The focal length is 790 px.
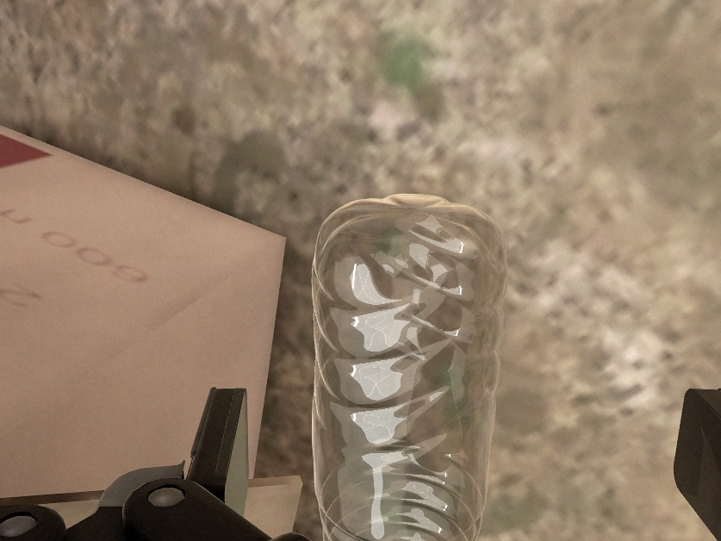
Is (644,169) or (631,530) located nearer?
(644,169)

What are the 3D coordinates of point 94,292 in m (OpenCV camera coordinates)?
(-0.087, 0.007, 0.261)

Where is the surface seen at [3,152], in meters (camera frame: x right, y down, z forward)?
(-0.153, -0.051, 0.343)

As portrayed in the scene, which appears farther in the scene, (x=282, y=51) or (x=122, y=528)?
(x=282, y=51)

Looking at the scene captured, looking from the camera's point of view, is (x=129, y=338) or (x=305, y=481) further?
(x=305, y=481)

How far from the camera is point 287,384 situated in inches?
13.67

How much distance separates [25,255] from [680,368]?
0.740ft

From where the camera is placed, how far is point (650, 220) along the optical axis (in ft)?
0.836

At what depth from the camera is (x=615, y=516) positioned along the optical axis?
0.297 meters

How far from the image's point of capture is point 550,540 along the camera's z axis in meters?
0.313

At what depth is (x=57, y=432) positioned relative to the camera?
0.730 ft

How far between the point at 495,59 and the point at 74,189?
0.176 m

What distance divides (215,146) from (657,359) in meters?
0.186

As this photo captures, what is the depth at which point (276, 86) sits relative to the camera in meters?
0.298

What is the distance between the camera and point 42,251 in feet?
0.904

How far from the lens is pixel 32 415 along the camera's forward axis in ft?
0.690

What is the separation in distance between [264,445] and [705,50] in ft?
0.803

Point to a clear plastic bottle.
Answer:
(433, 289)
